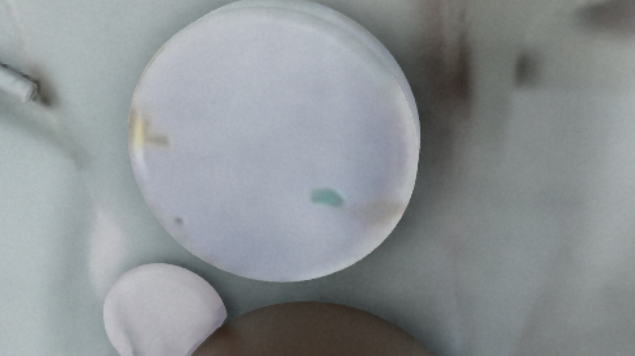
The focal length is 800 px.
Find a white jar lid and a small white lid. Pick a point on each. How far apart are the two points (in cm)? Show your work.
White jar lid: at (253, 98), depth ≈ 18.1 cm
Small white lid: at (166, 300), depth ≈ 21.3 cm
Offset across the image ≈ 5.9 cm
Depth offset = 21.3 − 18.1 = 3.2 cm
Straight-line distance = √(offset across the image² + depth offset²) = √(5.9² + 3.2²) = 6.7 cm
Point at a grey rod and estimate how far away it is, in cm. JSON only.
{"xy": [16, 87], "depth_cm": 19.5}
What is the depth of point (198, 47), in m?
0.177
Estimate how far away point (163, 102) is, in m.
0.182
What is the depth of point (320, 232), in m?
0.192
